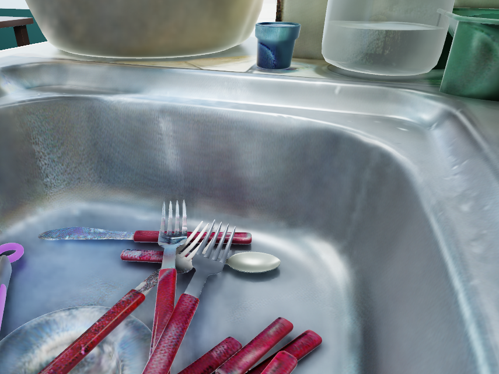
the small blue cup width across (cm) ... 3.5
range to the small blue cup (cm) ... 36.0
